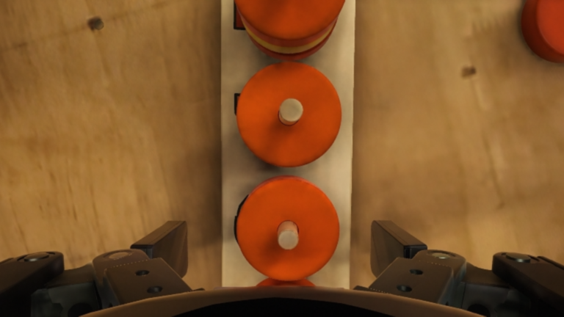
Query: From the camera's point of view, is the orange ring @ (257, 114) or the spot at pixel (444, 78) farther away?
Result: I think the spot at pixel (444, 78).
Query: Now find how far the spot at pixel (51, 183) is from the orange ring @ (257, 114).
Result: I get 4.1 inches.
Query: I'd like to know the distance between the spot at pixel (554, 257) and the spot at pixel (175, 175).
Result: About 6.8 inches.
